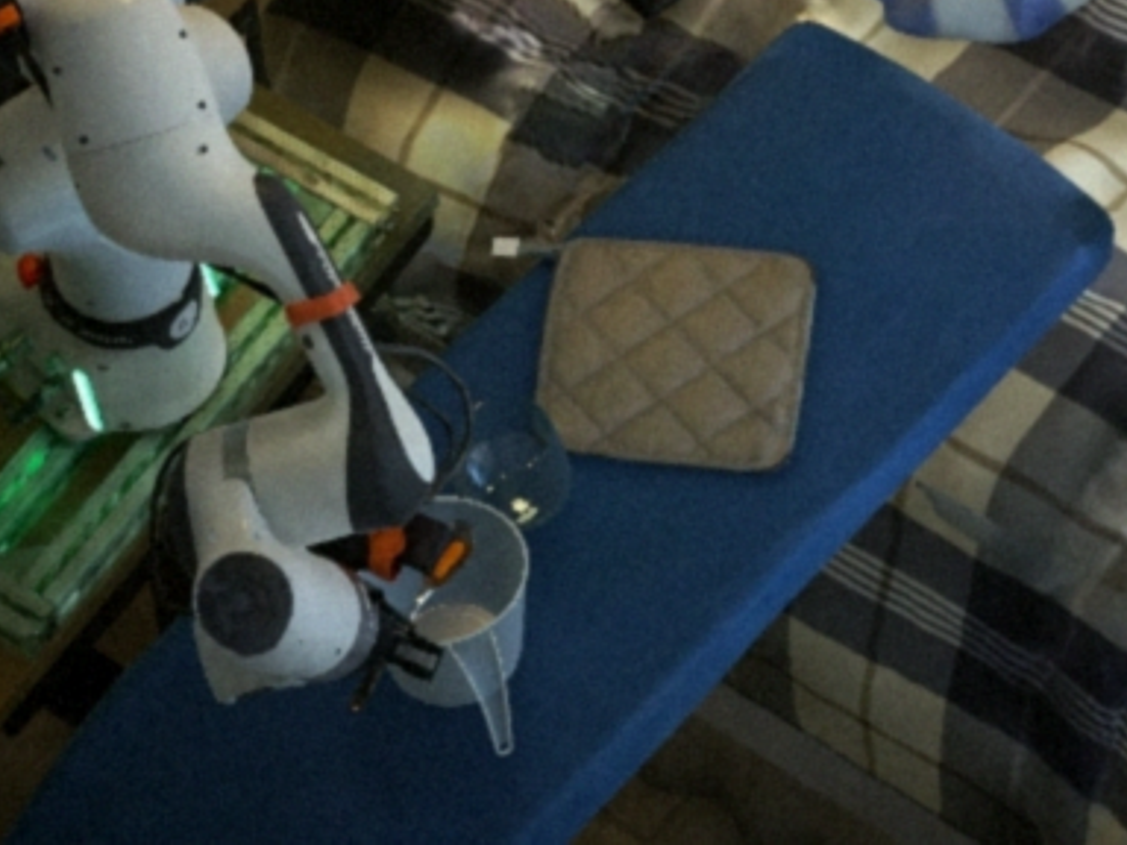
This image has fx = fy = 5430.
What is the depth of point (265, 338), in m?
4.434
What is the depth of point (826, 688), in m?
4.696
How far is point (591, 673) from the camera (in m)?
4.199
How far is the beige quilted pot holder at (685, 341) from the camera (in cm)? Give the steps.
Real span ≈ 21.5 cm
Edges: (540, 344), (806, 366)
Span in the image = √((806 − 540)² + (366 − 344)²) = 267 px
Distance = focal length × real span / span in the image = 5430 × 21.5 / 267 = 437.2 cm
